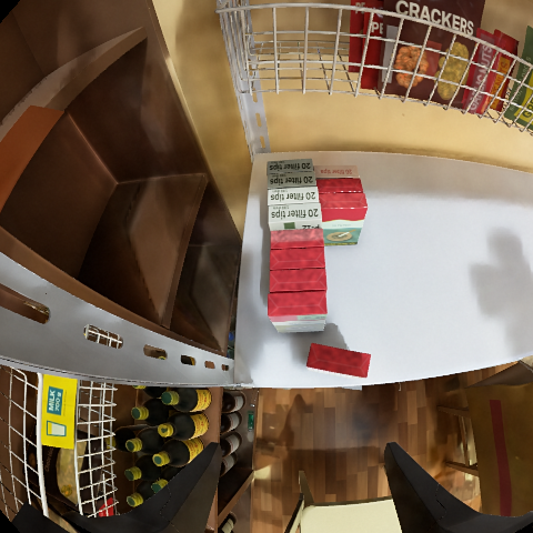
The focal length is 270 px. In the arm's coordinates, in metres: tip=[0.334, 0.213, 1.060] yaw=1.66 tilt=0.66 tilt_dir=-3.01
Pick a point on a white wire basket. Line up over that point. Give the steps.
White wire basket: at (40, 389)
Where the gripper would land: (309, 388)
Error right in the picture ≈ -0.231 m
Error up in the picture ≈ -0.005 m
Picture right, in the arm's axes = (cos(yaw), sin(yaw)) = (cos(1.66), sin(1.66)) = (-0.089, 0.996)
Picture up, in the arm's axes = (-sin(yaw), cos(yaw)) = (-0.996, -0.089)
Move = error right * picture right + error up * picture up = -0.231 * (-0.089, 0.996) + (-0.005) * (-0.996, -0.089) = (0.026, -0.230) m
New position = tip + move = (0.334, 0.213) + (0.026, -0.230) = (0.360, -0.017) m
Distance to move = sqrt(0.026^2 + (-0.230)^2) = 0.231 m
Lined up to begin with (within 0.02 m)? 0.231 >= 0.02, so no
